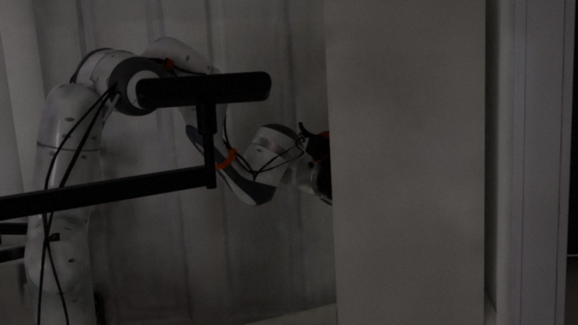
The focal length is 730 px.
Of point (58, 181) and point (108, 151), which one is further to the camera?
point (108, 151)

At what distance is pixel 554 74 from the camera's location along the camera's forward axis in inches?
46.40

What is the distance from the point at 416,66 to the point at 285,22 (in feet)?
2.020

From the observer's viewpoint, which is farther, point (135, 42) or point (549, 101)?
point (135, 42)

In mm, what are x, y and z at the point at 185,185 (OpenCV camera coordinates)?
(-133, 30, 945)

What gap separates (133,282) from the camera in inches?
79.59

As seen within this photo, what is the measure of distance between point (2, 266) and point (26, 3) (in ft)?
2.459

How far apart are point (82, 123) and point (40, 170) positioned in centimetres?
11.2

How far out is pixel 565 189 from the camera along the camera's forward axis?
1226 millimetres

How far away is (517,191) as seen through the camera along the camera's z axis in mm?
1223

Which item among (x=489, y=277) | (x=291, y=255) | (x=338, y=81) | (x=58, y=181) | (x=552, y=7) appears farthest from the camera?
(x=291, y=255)

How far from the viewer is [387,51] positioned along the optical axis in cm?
134.0

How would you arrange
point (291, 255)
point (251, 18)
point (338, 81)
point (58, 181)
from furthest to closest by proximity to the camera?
point (291, 255) > point (251, 18) > point (338, 81) > point (58, 181)

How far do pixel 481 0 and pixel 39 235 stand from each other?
88.1cm

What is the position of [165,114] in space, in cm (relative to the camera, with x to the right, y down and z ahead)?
(-32.5, -12.7, 192.3)

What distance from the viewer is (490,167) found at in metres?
1.476

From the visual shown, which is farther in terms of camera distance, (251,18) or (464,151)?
(251,18)

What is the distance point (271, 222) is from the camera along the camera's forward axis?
78.38 inches

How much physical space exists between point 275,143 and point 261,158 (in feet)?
0.148

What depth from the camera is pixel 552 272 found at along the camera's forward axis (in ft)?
4.122

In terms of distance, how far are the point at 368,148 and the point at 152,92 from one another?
567 mm

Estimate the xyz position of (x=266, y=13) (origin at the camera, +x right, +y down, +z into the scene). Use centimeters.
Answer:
(-5.9, -38.2, 186.8)

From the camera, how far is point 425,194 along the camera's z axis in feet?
4.581
